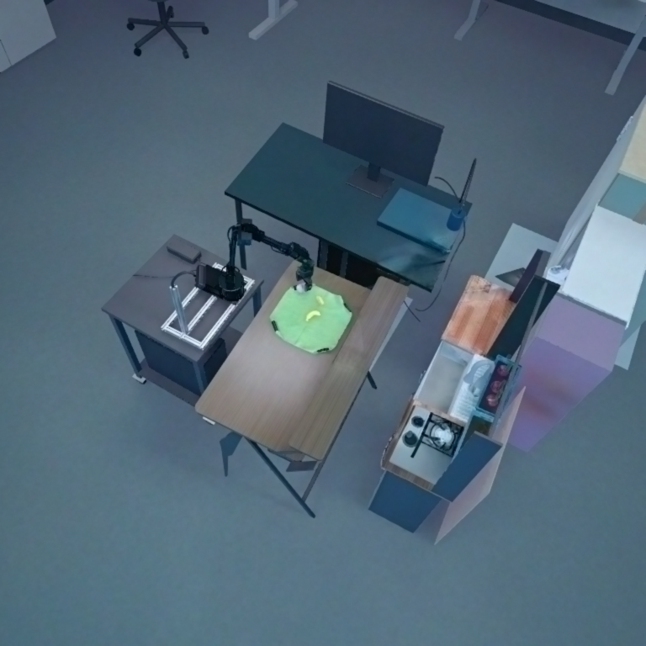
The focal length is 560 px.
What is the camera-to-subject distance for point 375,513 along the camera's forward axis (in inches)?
99.17

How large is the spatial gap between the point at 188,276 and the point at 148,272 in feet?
0.55

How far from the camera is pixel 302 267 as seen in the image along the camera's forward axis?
2.14 metres

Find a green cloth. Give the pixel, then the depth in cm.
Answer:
(311, 334), 217.9 cm

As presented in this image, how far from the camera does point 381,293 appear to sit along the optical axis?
215.5cm

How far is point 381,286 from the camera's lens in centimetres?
217.5

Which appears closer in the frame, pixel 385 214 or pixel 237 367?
pixel 237 367

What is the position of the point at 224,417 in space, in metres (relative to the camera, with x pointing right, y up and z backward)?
(-0.348, -0.334, -1.971)

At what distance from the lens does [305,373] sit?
2087 millimetres

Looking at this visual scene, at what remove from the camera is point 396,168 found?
2.62 meters

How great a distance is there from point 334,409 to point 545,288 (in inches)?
32.11

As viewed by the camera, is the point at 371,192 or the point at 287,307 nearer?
the point at 287,307

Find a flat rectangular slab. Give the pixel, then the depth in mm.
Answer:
(436, 235), 2583 mm

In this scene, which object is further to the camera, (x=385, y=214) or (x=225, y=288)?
(x=385, y=214)

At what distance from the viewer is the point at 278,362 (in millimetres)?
2107

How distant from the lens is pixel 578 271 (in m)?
2.27

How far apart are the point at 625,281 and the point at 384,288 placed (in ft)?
3.24

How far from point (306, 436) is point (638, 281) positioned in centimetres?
150.6

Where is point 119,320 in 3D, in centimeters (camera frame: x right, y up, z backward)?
(-84.7, 0.9, -232.1)
